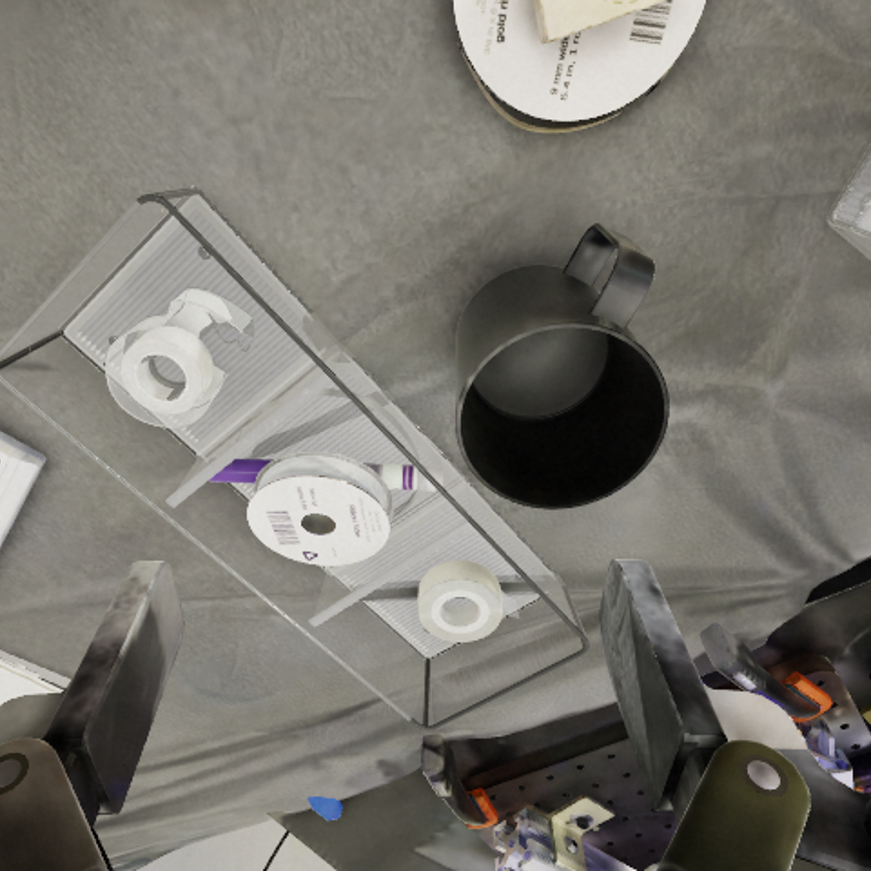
Input: What's the physical length of the black mug @ (581, 378)?
Output: Probably 111mm.
Input: For a 120mm opening, is the black mug @ (581, 378) narrow enough? Yes or no?
Output: Yes
